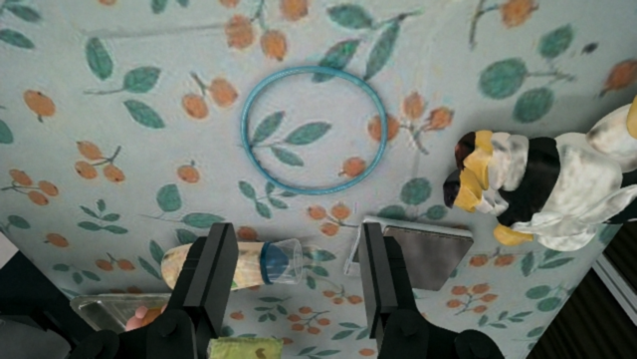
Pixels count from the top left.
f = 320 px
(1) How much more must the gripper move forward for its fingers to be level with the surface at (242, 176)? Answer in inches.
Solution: Roughly 6.6 in ahead of the tips.
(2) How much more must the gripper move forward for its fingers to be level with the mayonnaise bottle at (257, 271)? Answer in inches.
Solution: Roughly 4.8 in ahead of the tips.
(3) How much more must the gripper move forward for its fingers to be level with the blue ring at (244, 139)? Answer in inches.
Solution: Roughly 6.4 in ahead of the tips.
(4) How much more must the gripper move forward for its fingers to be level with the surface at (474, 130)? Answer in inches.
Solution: Roughly 6.4 in ahead of the tips.
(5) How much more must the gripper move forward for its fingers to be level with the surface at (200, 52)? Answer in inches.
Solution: Roughly 6.7 in ahead of the tips.
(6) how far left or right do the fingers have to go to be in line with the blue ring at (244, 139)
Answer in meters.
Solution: Should be 0.058 m left.
